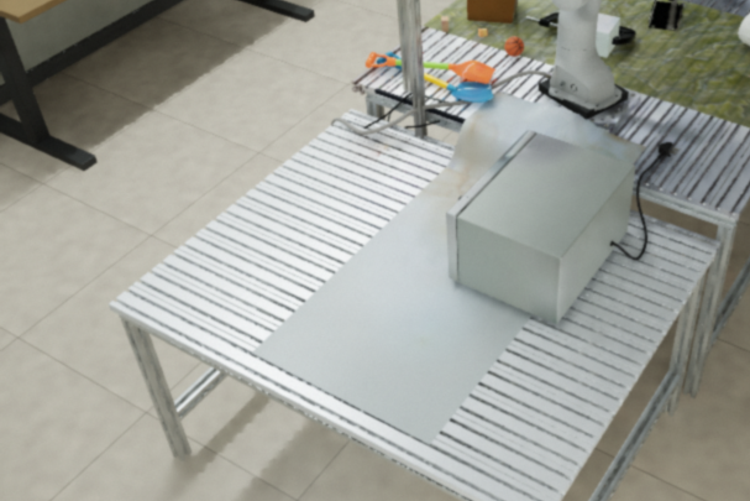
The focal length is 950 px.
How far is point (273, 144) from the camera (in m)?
3.952
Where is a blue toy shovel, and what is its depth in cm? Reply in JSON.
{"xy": [478, 93], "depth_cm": 282.5}
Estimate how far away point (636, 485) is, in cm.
271.4
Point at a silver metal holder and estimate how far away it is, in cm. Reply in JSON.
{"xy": [669, 15], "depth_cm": 317.9}
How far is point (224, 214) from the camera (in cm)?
261.0
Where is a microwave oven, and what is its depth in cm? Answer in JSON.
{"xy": [541, 204], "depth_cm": 226.5}
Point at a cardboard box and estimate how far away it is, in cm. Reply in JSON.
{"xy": [486, 5], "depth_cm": 313.5}
